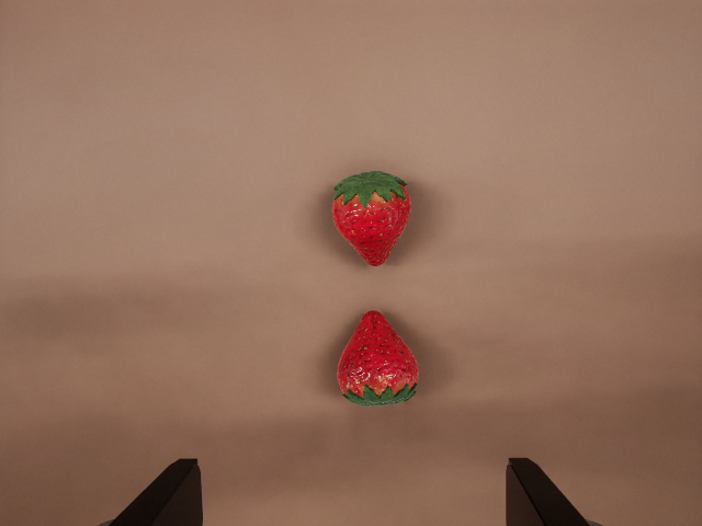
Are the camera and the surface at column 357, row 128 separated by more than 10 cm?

Yes.

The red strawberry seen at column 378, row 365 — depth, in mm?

Approximately 194 mm.

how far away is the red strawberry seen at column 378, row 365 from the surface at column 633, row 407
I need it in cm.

Approximately 12.3 cm.

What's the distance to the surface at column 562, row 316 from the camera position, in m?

Approximately 0.220 m.

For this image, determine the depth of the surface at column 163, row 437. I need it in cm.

Approximately 23.5 cm.

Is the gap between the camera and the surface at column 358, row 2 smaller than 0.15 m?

No.

